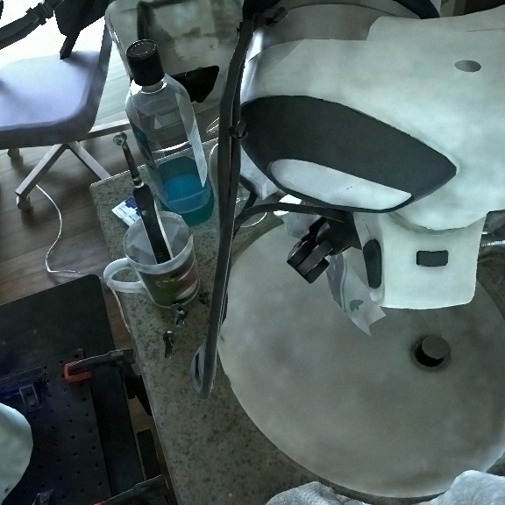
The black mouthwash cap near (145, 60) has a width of 1.6 inches.
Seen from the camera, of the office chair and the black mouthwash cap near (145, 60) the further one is the office chair.
